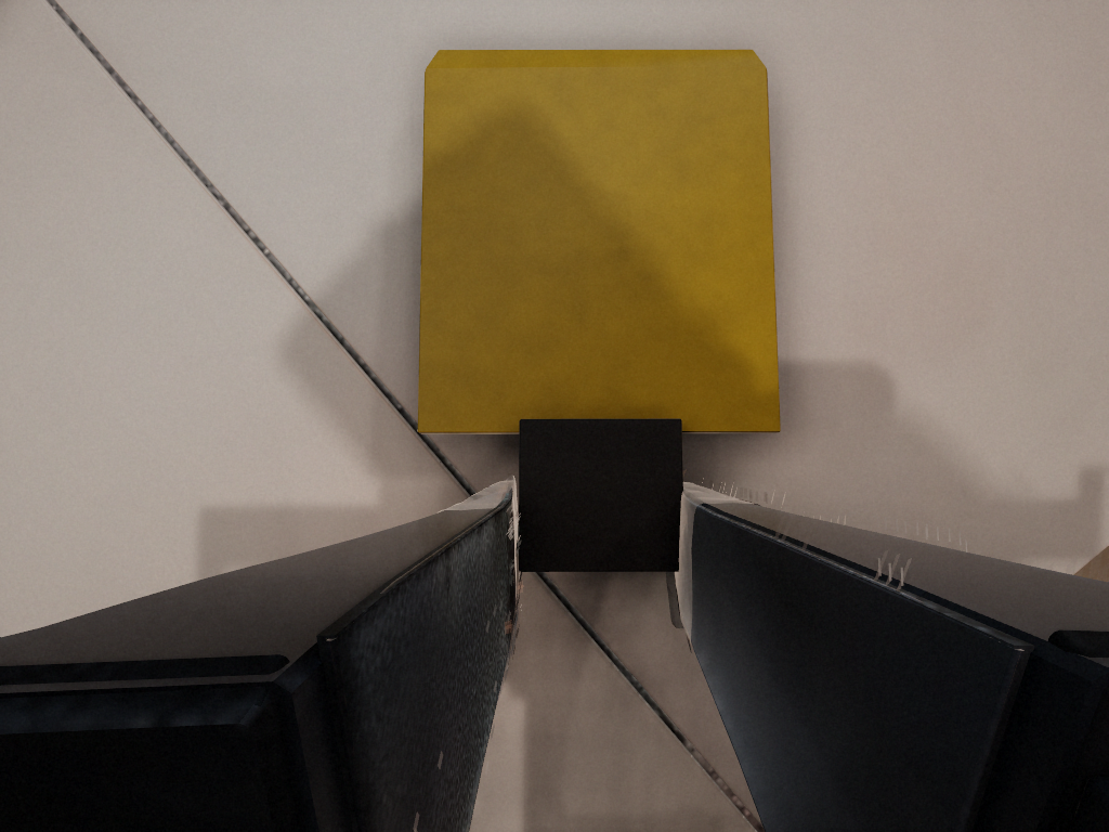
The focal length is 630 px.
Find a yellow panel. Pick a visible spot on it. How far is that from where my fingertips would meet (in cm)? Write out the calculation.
Where the fingertips would meet: pixel (596, 498), depth ≈ 11.1 cm
Yellow panel: pixel (653, 235), depth ≈ 10.7 cm
Forward = object depth - fingertip depth = 10.7 - 11.1 = -0.4 cm
Right of the fingertips ≈ 0.9 cm
Down from the fingertips ≈ -4.5 cm
Total distance = sqrt(forward^2 + right^2 + down^2) = sqrt((-0.4)^2 + 0.9^2 + (-4.5)^2) = 4.6 cm
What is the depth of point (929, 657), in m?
0.043
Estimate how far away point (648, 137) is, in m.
0.109
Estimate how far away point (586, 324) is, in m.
0.106
